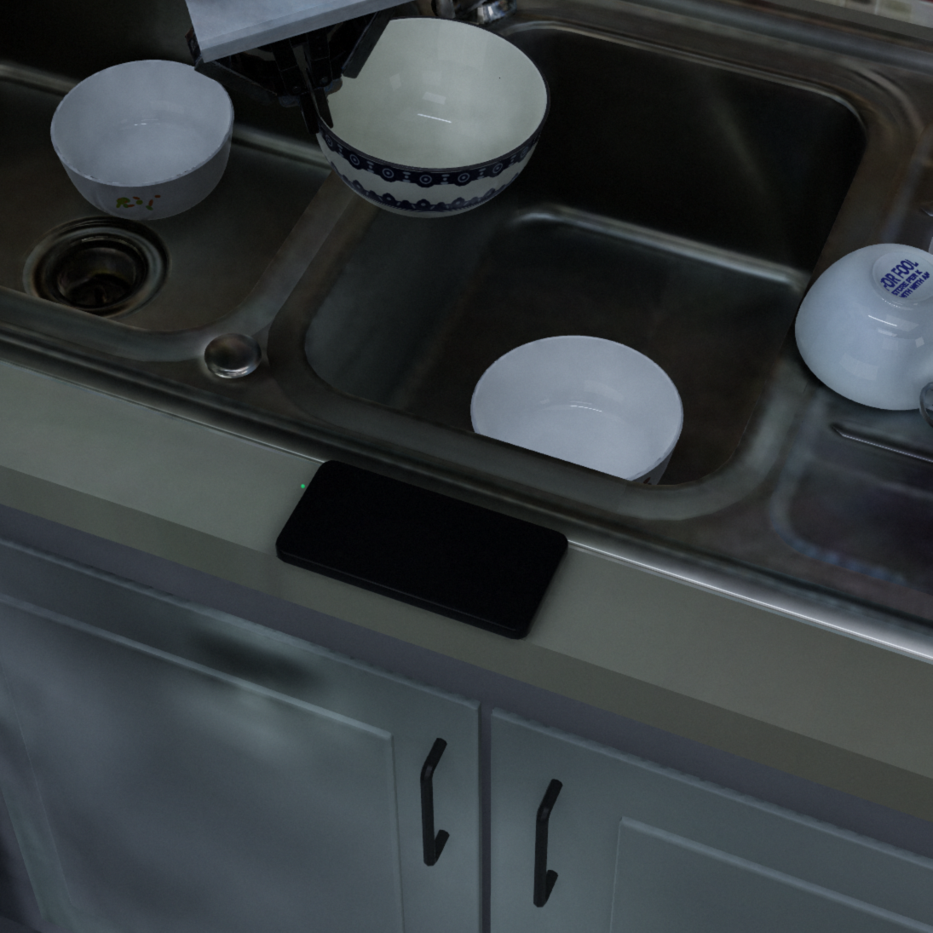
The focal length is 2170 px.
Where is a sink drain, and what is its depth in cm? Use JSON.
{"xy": [107, 279], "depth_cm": 171.5}
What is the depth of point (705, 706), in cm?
116.5
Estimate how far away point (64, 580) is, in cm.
139.2
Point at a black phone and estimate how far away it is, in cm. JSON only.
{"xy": [335, 538], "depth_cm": 123.1}
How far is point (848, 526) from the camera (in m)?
1.25
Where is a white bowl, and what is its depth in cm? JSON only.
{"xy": [141, 157], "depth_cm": 174.8}
